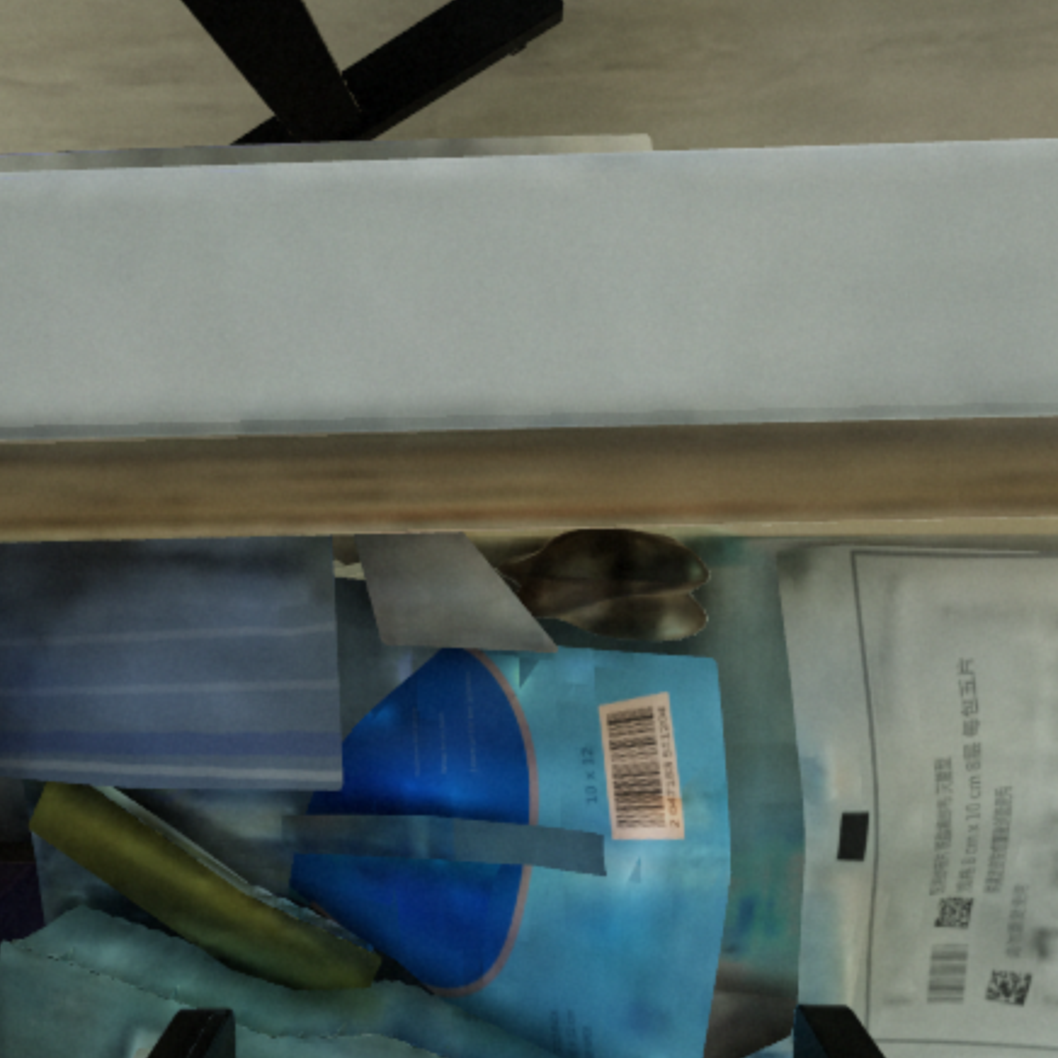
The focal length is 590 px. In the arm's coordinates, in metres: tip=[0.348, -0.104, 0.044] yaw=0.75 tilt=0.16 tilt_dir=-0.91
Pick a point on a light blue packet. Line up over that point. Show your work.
Light blue packet: pixel (569, 792)
Going straight down, the gripper lands at: (510, 835)
Offset right in the image ≈ 0.012 m
Offset up in the image ≈ 0.010 m
Image right, in the arm's axes = (cos(yaw), sin(yaw)) = (cos(0.75), sin(0.75)) = (0.732, 0.682)
Image up, in the arm's axes = (-sin(yaw), cos(yaw)) = (-0.682, 0.732)
Move = offset right * image right + offset up * image up = 0.012 * (0.732, 0.682) + 0.010 * (-0.682, 0.732) = (0.002, 0.016) m
Target = tip + move = (0.348, -0.104) + (0.002, 0.016) = (0.350, -0.088) m
Length of the move = sqrt(0.002^2 + 0.016^2) = 0.016 m
Lined up before the move (within 0.02 m)? 0.016 < 0.02, so yes
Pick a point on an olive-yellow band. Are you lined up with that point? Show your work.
Olive-yellow band: pixel (154, 850)
Going straight down, the gripper lands at: (510, 835)
Offset right in the image ≈ -0.089 m
Offset up in the image ≈ -0.017 m
Image right, in the arm's axes = (cos(yaw), sin(yaw)) = (cos(0.75), sin(0.75)) = (0.732, 0.682)
Image up, in the arm's axes = (-sin(yaw), cos(yaw)) = (-0.682, 0.732)
Move = offset right * image right + offset up * image up = -0.089 * (0.732, 0.682) + (-0.017) * (-0.682, 0.732) = (-0.054, -0.073) m
Target = tip + move = (0.348, -0.104) + (-0.054, -0.073) = (0.294, -0.177) m
Length of the move = sqrt((-0.054)^2 + (-0.073)^2) = 0.091 m
Lined up (within 0.02 m)? 0.091 >= 0.02, so no
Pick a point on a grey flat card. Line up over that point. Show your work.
Grey flat card: pixel (416, 581)
Going straight down, the gripper lands at: (510, 835)
Offset right in the image ≈ -0.020 m
Offset up in the image ≈ 0.056 m
Image right, in the arm's axes = (cos(yaw), sin(yaw)) = (cos(0.75), sin(0.75)) = (0.732, 0.682)
Image up, in the arm's axes = (-sin(yaw), cos(yaw)) = (-0.682, 0.732)
Move = offset right * image right + offset up * image up = -0.020 * (0.732, 0.682) + 0.056 * (-0.682, 0.732) = (-0.053, 0.027) m
Target = tip + move = (0.348, -0.104) + (-0.053, 0.027) = (0.295, -0.077) m
Length of the move = sqrt((-0.053)^2 + 0.027^2) = 0.059 m
Lined up before the move (within 0.02 m)? 0.059 >= 0.02, so no
